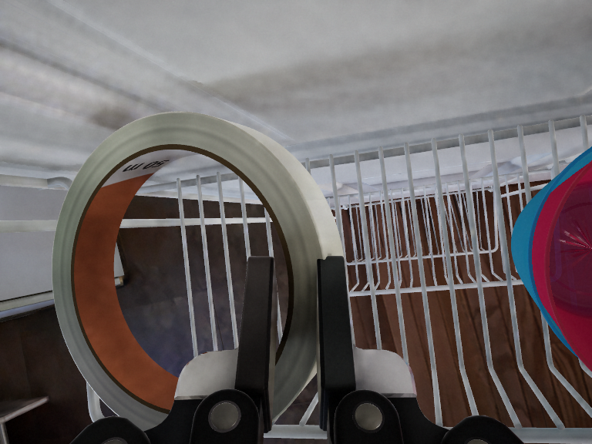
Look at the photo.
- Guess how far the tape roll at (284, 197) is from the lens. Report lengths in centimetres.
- 11.4 cm
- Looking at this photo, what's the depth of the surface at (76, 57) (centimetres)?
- 11.3 cm
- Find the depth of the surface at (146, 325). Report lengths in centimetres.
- 114.0 cm
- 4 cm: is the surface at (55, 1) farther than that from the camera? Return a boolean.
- true
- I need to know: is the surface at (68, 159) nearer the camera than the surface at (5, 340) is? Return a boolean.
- true
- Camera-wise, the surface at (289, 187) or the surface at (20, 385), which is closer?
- the surface at (289, 187)
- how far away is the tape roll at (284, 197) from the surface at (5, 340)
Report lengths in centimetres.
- 145.4 cm
